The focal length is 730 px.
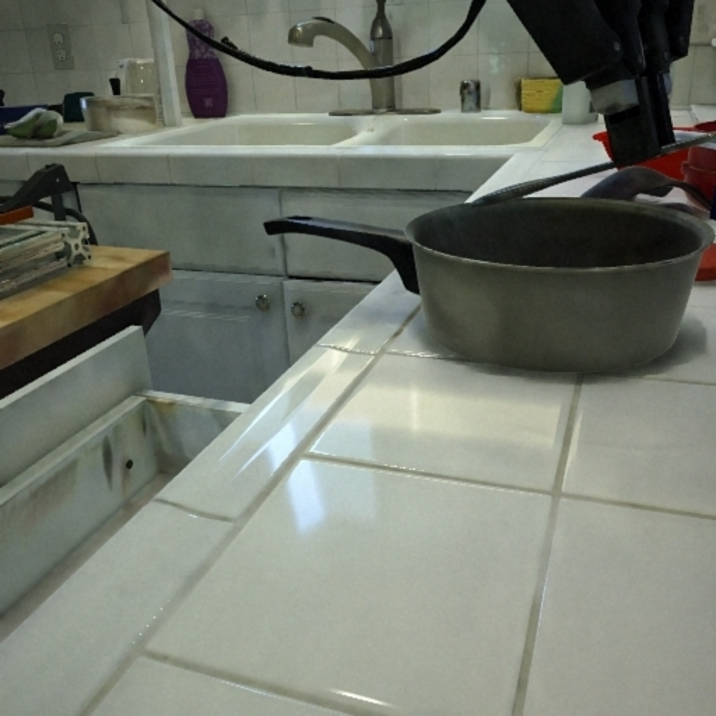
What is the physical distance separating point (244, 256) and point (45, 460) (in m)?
0.810

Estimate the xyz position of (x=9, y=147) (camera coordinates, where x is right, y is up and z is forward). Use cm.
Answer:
(-68.7, 41.4, 143.0)

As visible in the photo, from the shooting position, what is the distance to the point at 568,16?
0.306 meters

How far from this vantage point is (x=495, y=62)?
158.7 centimetres

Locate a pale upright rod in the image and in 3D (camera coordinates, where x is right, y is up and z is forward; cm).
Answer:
[158, 24], at (-43.3, 72.5, 157.9)

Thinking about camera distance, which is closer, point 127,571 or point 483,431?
point 127,571

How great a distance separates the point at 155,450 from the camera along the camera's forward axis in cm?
62.6

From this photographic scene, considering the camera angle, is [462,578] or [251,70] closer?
[462,578]

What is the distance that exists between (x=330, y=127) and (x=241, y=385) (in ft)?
2.137

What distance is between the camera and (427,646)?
8.00 inches

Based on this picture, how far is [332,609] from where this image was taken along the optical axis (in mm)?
219

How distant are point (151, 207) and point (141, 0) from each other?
81.6cm

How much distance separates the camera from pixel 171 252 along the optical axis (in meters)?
1.338

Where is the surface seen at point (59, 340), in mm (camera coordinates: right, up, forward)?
(-255, 15, 620)

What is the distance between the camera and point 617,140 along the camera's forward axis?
0.348 metres

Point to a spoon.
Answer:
[529, 186]

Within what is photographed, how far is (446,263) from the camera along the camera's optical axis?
363 mm

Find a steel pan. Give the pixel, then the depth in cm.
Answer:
(631, 263), 44.8 cm

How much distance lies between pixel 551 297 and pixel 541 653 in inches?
7.14

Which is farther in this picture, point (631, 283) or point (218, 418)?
point (218, 418)

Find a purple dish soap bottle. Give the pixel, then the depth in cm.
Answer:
(207, 86), 179.6 cm
